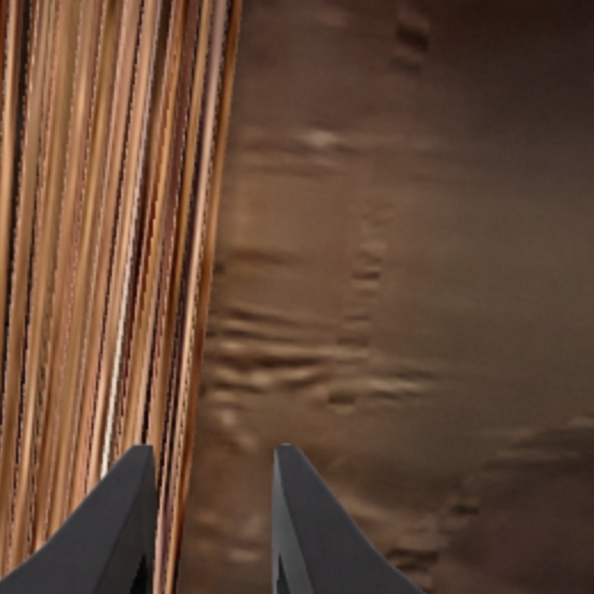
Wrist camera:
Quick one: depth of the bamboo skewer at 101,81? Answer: Estimated at 6.7 inches.
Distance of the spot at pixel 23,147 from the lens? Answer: 6.8 inches, roughly.
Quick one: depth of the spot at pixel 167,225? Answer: The camera is 7.1 inches from the spot at pixel 167,225.
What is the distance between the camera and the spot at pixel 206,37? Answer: Roughly 7.0 inches from the viewpoint.
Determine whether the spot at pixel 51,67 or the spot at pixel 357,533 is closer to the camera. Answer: The spot at pixel 357,533 is closer.
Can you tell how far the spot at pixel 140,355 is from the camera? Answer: Roughly 6.9 inches from the viewpoint.
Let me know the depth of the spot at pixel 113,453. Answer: Maybe 7.1 inches.
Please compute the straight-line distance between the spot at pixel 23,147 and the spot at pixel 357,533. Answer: Estimated: 4.8 inches.
